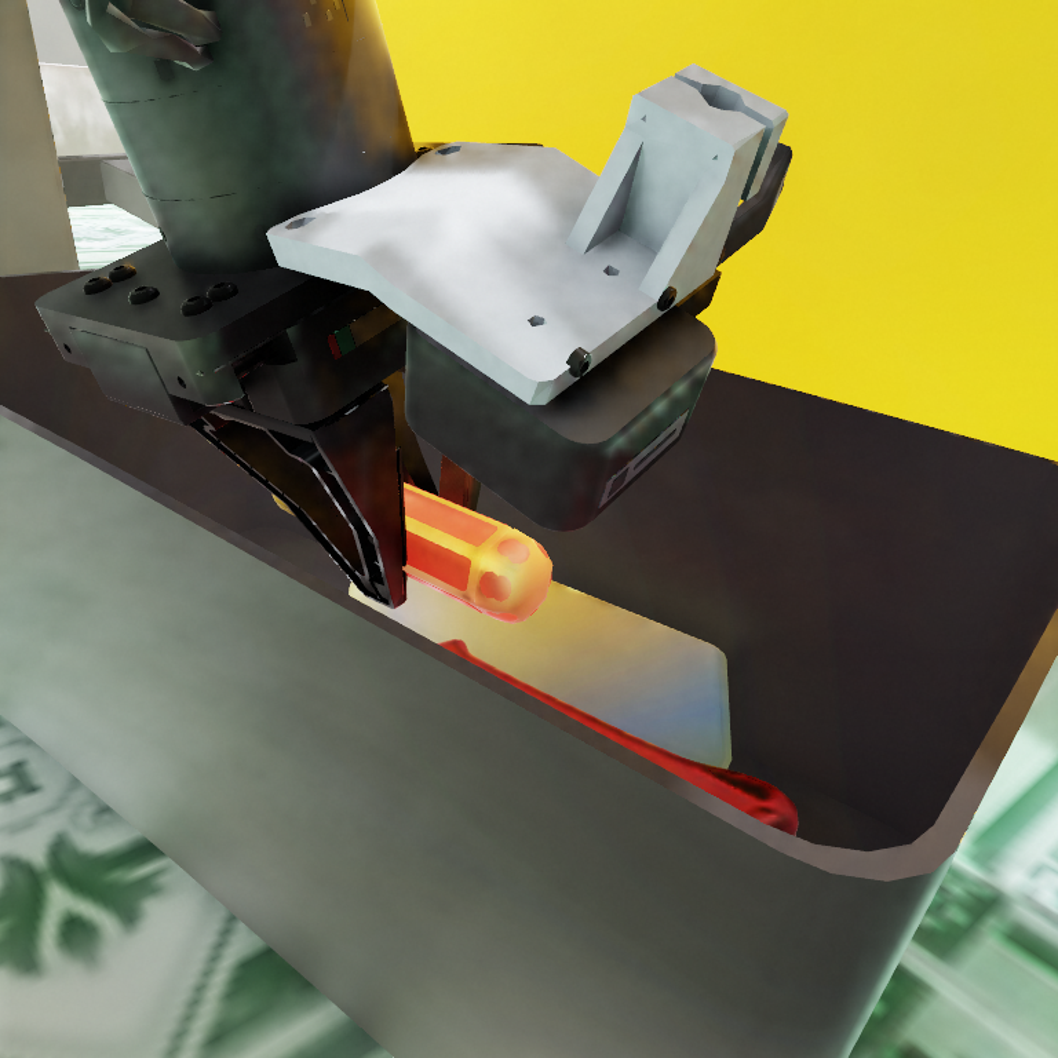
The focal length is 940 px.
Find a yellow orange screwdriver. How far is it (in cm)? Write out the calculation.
Position in the image: (455, 546)
Edge pixels: (451, 597), (485, 516)
Apparent size = √((485 − 451)² + (597 − 516)²) = 88 px
True size ≈ 2.2 cm
Depth = focal length × true size ÷ apparent size = 940 × 2.2 ÷ 88 = 23.5 cm
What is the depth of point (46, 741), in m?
0.26
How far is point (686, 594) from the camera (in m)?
0.29
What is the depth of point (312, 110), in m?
0.17
